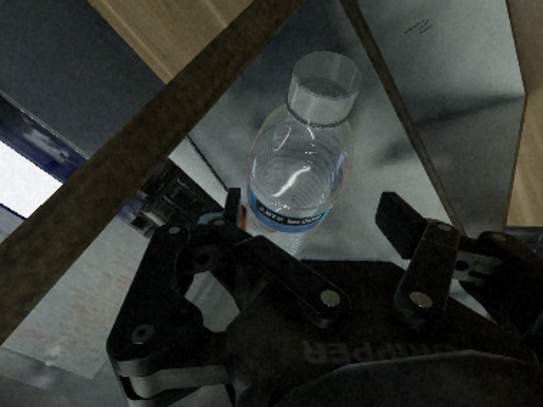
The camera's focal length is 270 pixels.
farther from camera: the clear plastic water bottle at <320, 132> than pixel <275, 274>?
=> Yes.
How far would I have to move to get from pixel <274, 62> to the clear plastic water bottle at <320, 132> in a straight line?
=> Roughly 64 millimetres in a straight line.
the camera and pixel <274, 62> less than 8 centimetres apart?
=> No.
